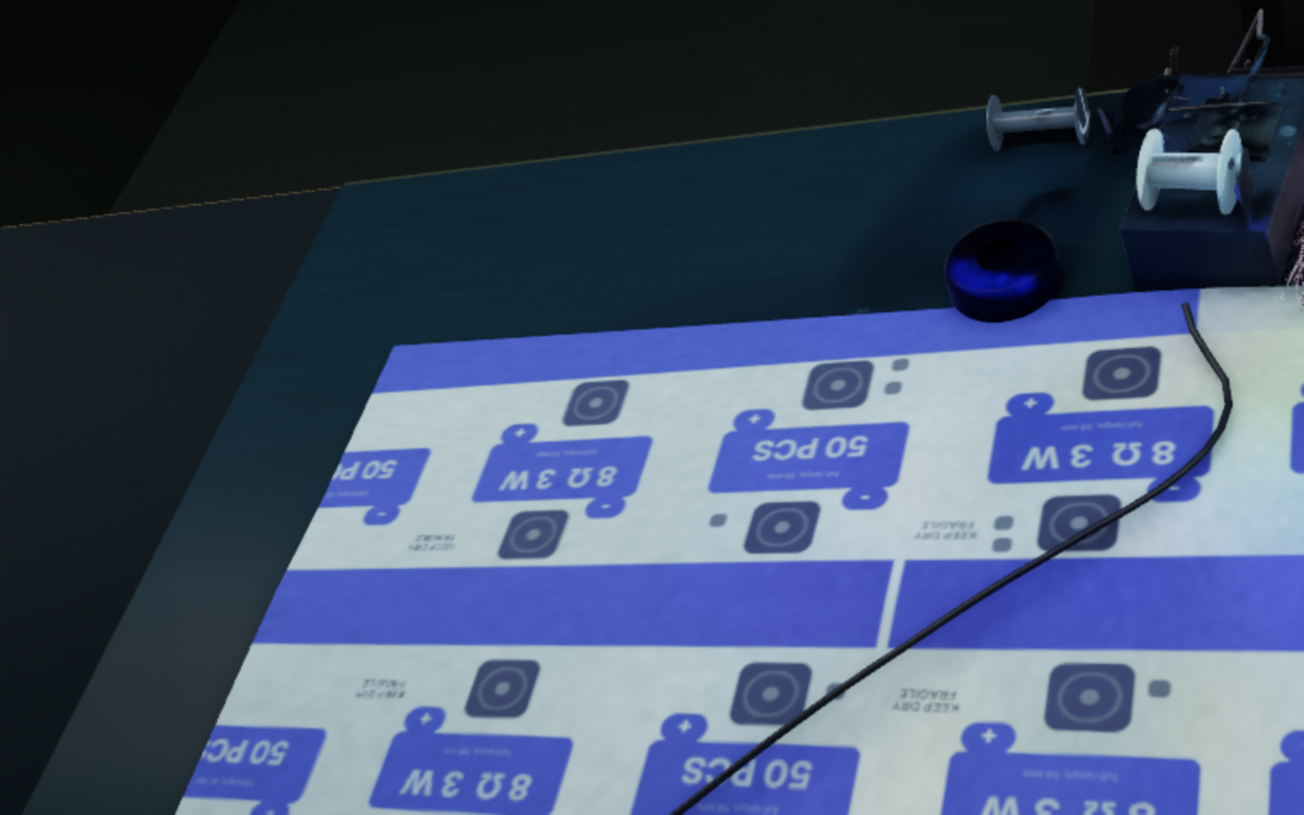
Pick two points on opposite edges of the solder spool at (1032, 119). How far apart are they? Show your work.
Physical span ≈ 9.8 cm
Edges: (986, 123), (1087, 115)
Apparent span = √((1087 − 986)² + (123 − 115)²) = 101 px
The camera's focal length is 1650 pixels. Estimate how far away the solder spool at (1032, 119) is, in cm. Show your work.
Depth = focal length × physical span / apparent span = 1650 × 9.8 / 101 = 160.1 cm
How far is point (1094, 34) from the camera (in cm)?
251.4
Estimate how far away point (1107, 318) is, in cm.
147.6
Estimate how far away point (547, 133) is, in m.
3.333
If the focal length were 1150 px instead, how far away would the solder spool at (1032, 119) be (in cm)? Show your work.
Depth = focal length × physical span / apparent span = 1150 × 9.8 / 101 = 111.6 cm
